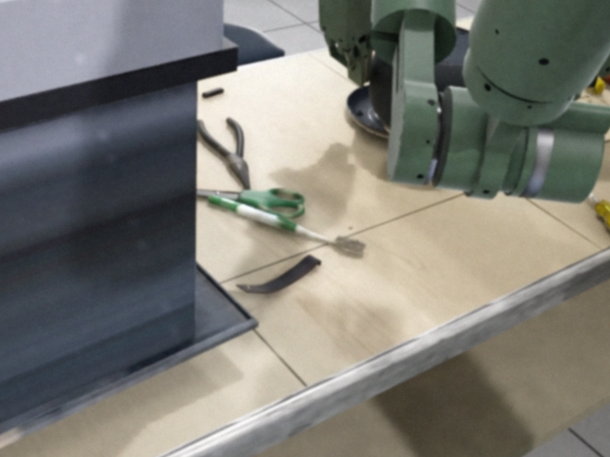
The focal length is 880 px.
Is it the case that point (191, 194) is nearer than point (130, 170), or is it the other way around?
point (130, 170)

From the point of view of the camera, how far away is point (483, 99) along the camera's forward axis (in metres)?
0.51

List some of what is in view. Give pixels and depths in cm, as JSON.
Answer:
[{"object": "black pliers", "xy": [241, 173], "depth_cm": 102.8}, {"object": "green-handled scissors", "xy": [256, 202], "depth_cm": 98.0}, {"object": "black strap", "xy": [290, 276], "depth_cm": 88.9}, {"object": "yellow-handled screwdriver", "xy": [605, 210], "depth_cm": 101.4}]

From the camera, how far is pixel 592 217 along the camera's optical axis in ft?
3.37

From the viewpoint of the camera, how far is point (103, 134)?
58.0 cm

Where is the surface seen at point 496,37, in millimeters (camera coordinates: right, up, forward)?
(101, 101, 462)

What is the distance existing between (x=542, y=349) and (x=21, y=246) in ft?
3.75

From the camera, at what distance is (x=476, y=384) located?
145.0cm

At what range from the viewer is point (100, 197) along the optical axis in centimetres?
60.5

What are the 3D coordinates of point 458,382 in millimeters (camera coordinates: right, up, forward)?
(256, -257, 1450)

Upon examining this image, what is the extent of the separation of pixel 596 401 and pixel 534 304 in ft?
2.00

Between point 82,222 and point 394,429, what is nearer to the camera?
point 82,222

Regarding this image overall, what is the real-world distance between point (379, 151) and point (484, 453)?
0.52 m

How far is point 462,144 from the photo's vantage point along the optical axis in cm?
55.9

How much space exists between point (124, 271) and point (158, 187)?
0.232 feet

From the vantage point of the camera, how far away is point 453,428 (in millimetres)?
1367

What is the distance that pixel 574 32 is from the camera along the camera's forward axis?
43.0 centimetres

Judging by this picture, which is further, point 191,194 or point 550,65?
point 191,194
